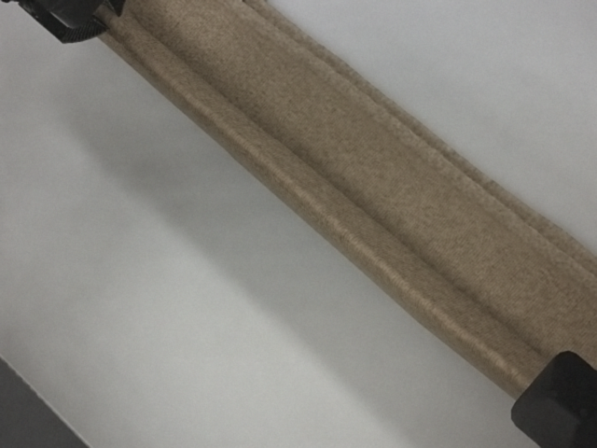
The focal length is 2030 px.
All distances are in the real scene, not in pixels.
> how far pixel column 177, row 320 from pixel column 279, row 95
No need to be exact. Reply in plain English.
I get 0.2 m.
> Where along the depth axis is pixel column 491, row 335, counting from the camera? No need to be exact. Reply in plain English.
Roughly 1.4 m.
> In this picture, how far from the camera is pixel column 138, row 185? No need to be exact. Reply in plain English.
1.5 m, roughly.
